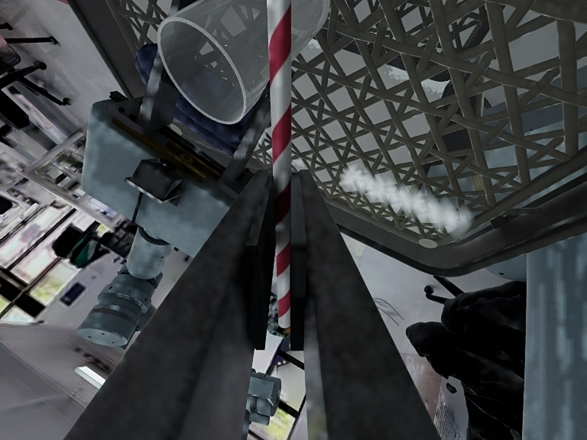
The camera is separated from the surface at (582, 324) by 16.0 inches.
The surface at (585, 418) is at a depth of 13.8 inches.
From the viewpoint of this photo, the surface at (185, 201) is 8.0 inches away.
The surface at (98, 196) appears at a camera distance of 8.7 inches.
